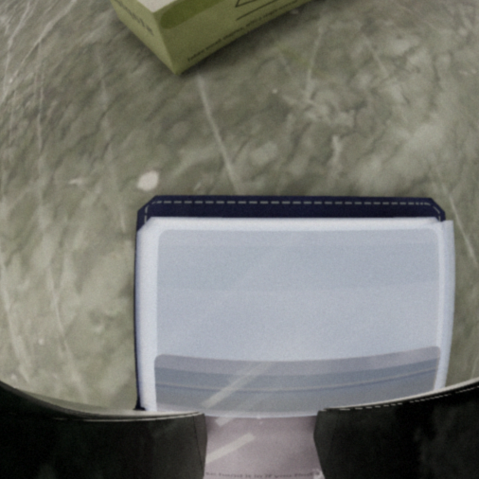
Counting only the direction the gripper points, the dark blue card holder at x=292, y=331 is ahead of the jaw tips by 0.7 centimeters.
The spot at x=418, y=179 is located 9.2 centimeters from the end effector's fingertips.
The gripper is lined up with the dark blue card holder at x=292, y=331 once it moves 0.8 centimeters to the right and 2.0 centimeters up.
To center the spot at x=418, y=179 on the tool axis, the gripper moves 6.0 centimeters to the right and 6.2 centimeters up.
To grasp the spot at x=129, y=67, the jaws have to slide left.
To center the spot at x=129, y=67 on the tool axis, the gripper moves 5.2 centimeters to the left and 11.0 centimeters up.
